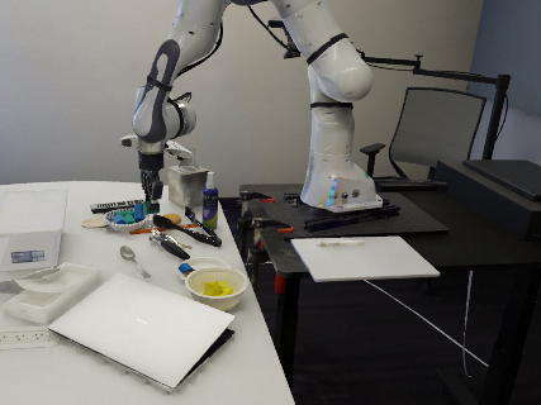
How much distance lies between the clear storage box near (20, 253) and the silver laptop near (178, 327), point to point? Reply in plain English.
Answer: I'd say 0.54 m.
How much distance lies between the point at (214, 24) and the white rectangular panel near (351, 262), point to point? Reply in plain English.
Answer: I'd say 0.64 m.
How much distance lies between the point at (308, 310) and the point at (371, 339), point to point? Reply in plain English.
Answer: I'd say 0.36 m.
